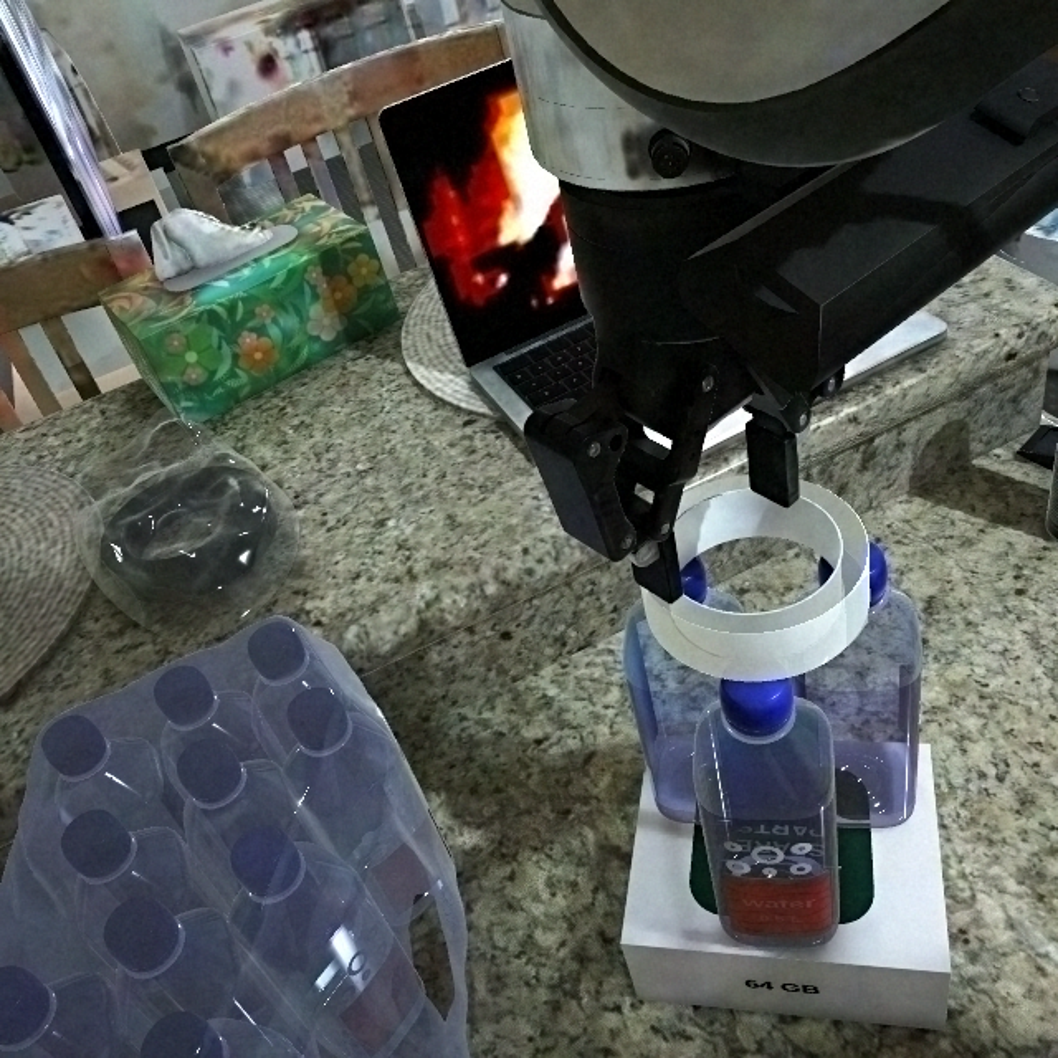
Taking depth into account, the white tape roll at pixel (792, 637) and the green tissue box at pixel (207, 326) are 65.5 centimetres apart.
Of the water bottle at pixel (772, 857) and the green tissue box at pixel (207, 326), the one in front from the camera's view is the water bottle.
Width-wise, the green tissue box at pixel (207, 326) comes in at 16.3 centimetres.
The white tape roll at pixel (792, 637) lies at roughly 42.4 centimetres from the camera.
